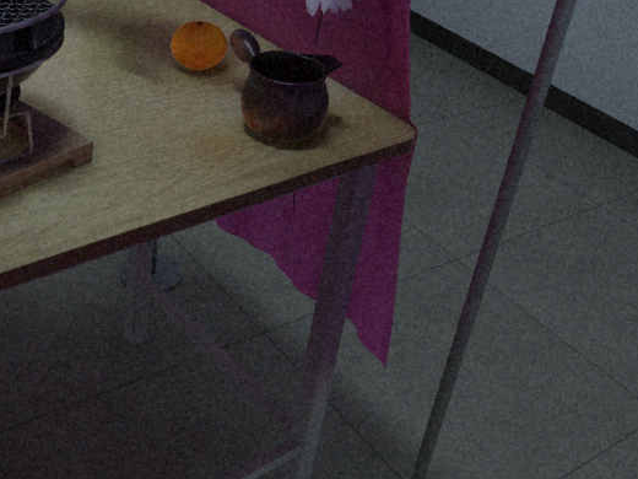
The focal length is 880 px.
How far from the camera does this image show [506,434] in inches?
69.39

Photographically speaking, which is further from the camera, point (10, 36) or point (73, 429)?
point (73, 429)

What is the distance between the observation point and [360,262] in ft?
4.45

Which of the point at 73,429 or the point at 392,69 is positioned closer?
the point at 392,69

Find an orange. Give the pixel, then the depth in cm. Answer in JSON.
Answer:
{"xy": [201, 49], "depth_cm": 114.8}

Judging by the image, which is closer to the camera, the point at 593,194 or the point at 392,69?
the point at 392,69

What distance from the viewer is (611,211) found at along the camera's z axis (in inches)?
100.83

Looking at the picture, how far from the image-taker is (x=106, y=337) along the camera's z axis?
5.923 ft

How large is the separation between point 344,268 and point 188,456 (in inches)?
22.49

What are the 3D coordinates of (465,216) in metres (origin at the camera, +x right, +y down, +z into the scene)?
(0.401, -0.064, 2.414)

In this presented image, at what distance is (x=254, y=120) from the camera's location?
3.379 feet

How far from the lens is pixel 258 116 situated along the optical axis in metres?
1.02

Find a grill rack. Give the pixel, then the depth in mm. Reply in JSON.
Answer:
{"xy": [30, 22], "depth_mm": 795}

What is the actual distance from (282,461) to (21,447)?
482 millimetres

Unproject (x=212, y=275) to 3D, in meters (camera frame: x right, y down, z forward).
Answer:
(-0.246, 0.082, 2.027)

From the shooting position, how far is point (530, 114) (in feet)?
3.58

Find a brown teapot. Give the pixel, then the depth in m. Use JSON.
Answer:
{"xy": [277, 97], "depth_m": 1.006}

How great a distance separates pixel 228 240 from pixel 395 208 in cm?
98.0

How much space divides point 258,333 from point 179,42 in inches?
34.34

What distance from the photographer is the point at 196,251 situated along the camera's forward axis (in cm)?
209.5
